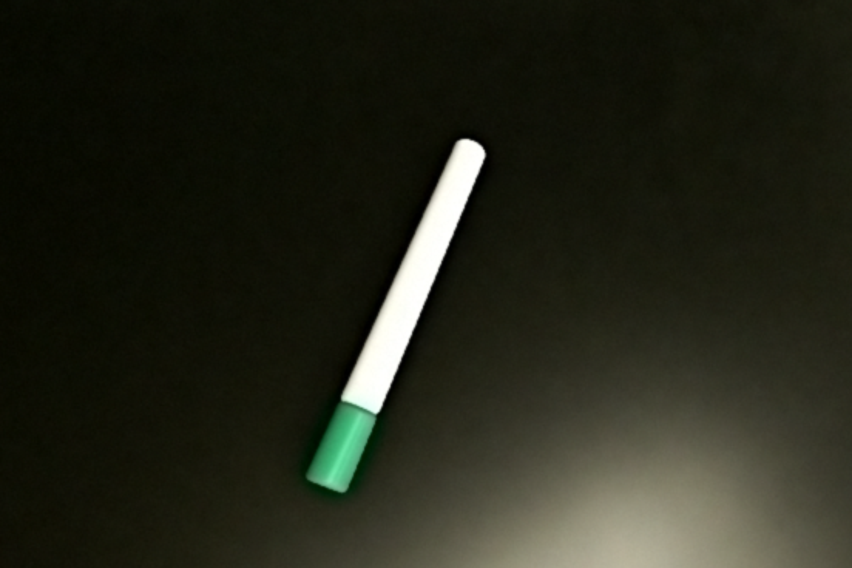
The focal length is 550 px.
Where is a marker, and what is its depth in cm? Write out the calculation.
Location: (406, 304)
Edges: (324, 486), (478, 144)
Size in the image = sqrt((478 - 324)^2 + (486 - 144)^2) = 375 px
Physical size ≈ 15.3 cm
Distance = focal length * physical size / size in the image = 550 * 15.3 / 375 = 22.4 cm
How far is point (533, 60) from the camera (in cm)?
30.4
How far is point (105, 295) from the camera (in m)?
0.22
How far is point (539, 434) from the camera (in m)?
0.22
